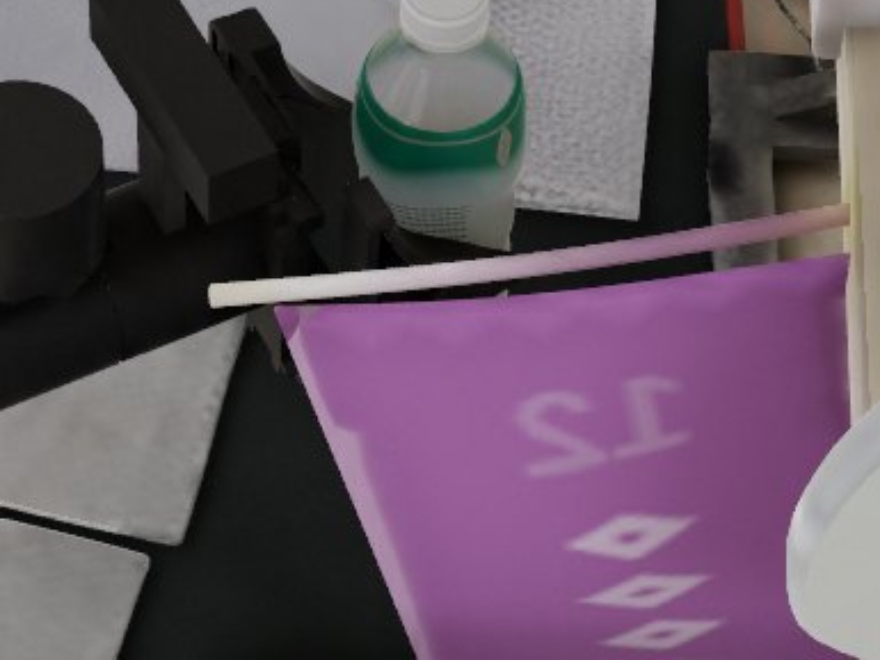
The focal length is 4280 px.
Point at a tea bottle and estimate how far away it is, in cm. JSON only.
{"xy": [462, 108], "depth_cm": 147.1}
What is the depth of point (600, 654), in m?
1.147
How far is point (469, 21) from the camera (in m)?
1.451
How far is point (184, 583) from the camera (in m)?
1.557
